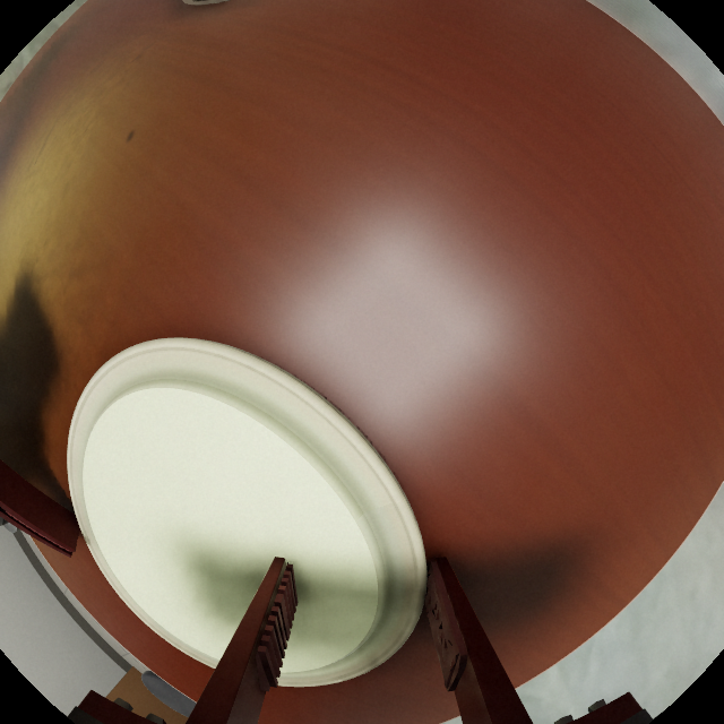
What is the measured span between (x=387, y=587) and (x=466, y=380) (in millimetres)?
78

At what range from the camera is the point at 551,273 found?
0.090 metres

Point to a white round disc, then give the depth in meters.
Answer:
(234,449), 0.094 meters

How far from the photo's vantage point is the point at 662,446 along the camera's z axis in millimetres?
87

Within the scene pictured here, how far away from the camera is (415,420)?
0.096 m

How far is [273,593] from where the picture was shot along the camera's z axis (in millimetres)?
75

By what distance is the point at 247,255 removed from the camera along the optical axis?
0.324 ft

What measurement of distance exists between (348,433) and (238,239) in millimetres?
75

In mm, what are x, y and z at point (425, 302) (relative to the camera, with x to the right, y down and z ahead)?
(19, -18, 94)

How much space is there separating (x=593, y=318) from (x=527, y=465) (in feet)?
0.182

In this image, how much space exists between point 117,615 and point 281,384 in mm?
215

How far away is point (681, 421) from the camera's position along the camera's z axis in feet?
0.280

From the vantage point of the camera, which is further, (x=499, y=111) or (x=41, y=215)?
(x=41, y=215)

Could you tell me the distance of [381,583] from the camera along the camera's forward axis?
0.092m

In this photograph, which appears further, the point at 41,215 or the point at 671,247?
the point at 41,215

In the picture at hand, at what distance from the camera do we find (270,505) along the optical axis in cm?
9.3

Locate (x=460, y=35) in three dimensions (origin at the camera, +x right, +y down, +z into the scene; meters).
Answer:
(0.046, -0.153, 0.087)
